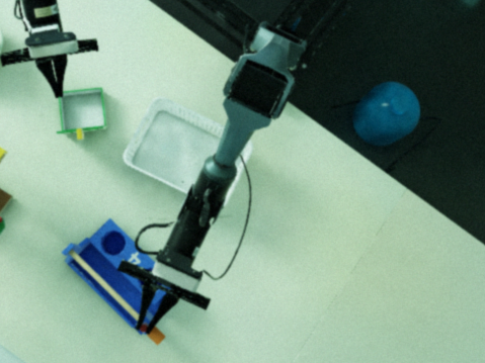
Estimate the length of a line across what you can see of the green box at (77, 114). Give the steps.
True size ≈ 8.5 cm
Opposite edges: (60, 116), (105, 111)
Apparent size = sqrt((105 - 60)^2 + (116 - 111)^2) = 45 px
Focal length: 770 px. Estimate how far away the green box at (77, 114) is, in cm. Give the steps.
Distance = focal length * true size / apparent size = 770 * 8.5 / 45 = 145.4 cm
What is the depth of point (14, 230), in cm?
147.8
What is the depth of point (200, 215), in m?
1.293
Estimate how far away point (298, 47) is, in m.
1.428
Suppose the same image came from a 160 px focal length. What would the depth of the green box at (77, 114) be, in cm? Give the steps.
Distance = focal length * true size / apparent size = 160 * 8.5 / 45 = 30.2 cm
